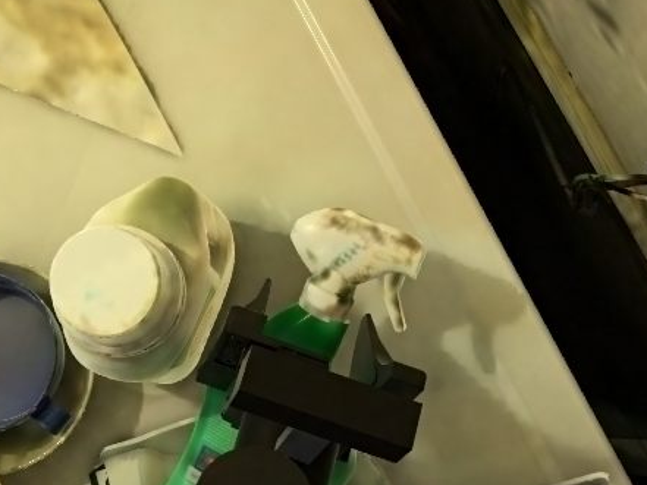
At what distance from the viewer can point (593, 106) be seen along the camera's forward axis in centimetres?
91.0

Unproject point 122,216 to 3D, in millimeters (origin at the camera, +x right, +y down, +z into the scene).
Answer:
(-115, -15, 705)

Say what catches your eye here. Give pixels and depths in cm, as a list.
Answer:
- blue cup (3,340): 83.5 cm
- white bottle (207,282): 73.1 cm

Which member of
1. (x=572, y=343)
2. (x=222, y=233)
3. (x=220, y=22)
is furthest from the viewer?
(x=572, y=343)

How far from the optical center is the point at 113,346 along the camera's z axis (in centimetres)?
66.7

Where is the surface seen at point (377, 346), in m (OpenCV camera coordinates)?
(0.032, 0.062, 0.739)

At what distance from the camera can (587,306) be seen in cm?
114.4

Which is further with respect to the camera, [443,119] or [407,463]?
[443,119]

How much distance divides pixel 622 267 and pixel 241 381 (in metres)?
0.487

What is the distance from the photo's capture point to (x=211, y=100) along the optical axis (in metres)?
0.884

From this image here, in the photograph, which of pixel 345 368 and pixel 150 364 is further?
pixel 345 368

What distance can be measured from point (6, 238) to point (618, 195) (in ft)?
1.462

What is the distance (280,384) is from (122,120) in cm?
34.1

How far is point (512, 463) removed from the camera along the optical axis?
846 millimetres

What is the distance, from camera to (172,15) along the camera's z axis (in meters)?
0.893

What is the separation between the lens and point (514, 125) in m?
1.079

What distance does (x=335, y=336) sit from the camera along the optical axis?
2.529 ft

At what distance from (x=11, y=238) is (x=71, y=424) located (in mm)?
151
